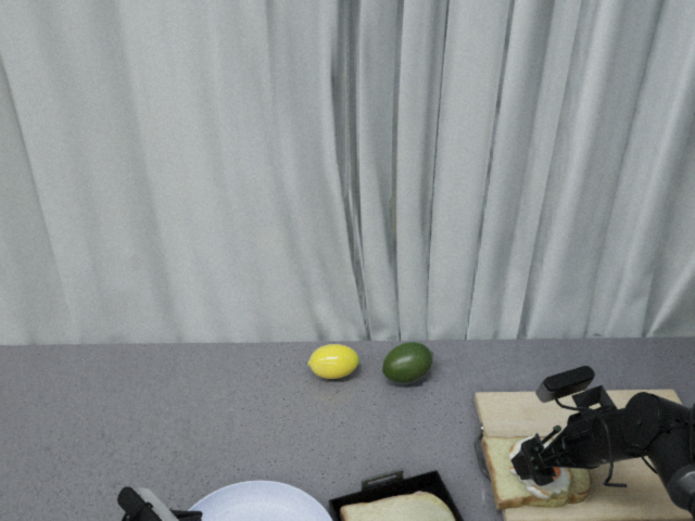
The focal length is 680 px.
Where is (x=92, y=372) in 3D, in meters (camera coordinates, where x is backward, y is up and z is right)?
(-1.145, -0.188, -0.426)

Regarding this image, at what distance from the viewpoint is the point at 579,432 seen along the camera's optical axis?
83.2 cm

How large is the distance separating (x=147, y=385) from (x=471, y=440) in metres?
0.53

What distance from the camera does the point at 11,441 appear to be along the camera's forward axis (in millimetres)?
1026

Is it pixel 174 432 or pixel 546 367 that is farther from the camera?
pixel 546 367

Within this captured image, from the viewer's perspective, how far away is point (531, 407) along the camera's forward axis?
106.5 centimetres

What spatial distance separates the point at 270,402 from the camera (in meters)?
1.09

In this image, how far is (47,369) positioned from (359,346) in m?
0.53

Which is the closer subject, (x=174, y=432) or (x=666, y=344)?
(x=174, y=432)

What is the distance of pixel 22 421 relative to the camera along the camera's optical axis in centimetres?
105.7

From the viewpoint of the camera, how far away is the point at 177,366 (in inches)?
45.66

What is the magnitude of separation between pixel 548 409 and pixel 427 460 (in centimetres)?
21.4

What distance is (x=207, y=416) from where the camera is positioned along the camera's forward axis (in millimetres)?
1069

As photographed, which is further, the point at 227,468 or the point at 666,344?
the point at 666,344

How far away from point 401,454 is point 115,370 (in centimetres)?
49.9

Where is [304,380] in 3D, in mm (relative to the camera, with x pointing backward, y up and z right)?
(-1135, -199, -71)

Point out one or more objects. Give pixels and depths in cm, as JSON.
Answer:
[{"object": "dark green lime", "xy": [402, 370], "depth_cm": 109.2}, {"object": "bread slice", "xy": [504, 487], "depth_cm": 92.3}, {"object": "yellow lemon", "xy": [346, 358], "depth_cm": 110.9}]

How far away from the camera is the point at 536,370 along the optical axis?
115.8cm
